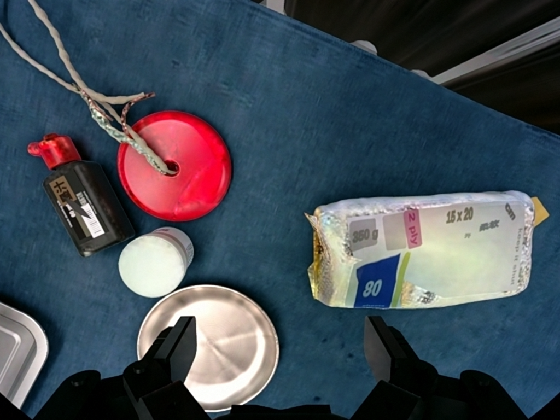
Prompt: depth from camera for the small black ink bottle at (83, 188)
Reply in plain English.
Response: The small black ink bottle at (83, 188) is at a depth of 25.8cm.

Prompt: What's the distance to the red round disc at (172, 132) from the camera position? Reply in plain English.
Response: The range from the camera to the red round disc at (172, 132) is 26.8cm.

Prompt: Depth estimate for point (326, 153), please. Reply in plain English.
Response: In this image, the depth of point (326, 153) is roughly 29.4cm.

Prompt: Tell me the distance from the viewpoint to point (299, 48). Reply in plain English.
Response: Point (299, 48) has a depth from the camera of 27.7cm.

